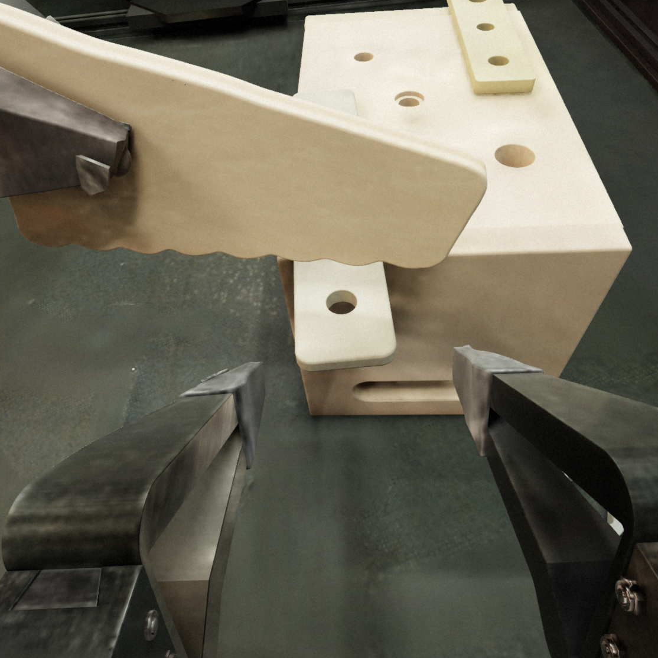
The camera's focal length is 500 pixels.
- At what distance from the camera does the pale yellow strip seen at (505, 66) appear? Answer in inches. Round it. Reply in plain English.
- The depth of the pale yellow strip seen at (505, 66) is 9 in.
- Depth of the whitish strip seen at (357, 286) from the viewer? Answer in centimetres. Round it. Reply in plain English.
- From the viewpoint of this photo, the whitish strip seen at (357, 286) is 16 cm away.
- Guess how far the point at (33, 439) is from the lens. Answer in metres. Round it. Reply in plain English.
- The point at (33, 439) sits 0.29 m from the camera.
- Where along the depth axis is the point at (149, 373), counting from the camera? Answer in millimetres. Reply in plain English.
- Seen from the camera, the point at (149, 373) lies at a depth of 310 mm.
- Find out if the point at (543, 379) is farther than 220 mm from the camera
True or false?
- False
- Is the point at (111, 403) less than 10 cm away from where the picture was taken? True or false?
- False
